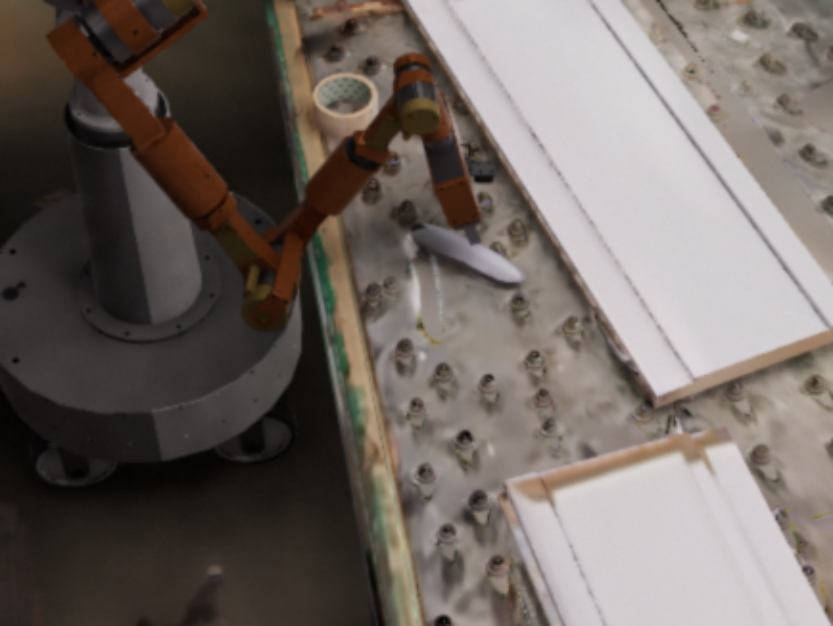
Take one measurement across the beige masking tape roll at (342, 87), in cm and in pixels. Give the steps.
Physical size ≈ 9.3 cm
Opposite edges: (313, 106), (378, 106)
Size in pixels = 378 - 313 = 65 px
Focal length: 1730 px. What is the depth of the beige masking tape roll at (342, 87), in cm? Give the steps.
Depth = focal length * physical size / size in pixels = 1730 * 9.3 / 65 = 247.5 cm
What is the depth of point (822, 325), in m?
2.25
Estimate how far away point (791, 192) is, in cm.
247.5
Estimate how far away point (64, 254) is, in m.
3.07
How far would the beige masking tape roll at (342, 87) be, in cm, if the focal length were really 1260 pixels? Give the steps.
Depth = focal length * physical size / size in pixels = 1260 * 9.3 / 65 = 180.3 cm
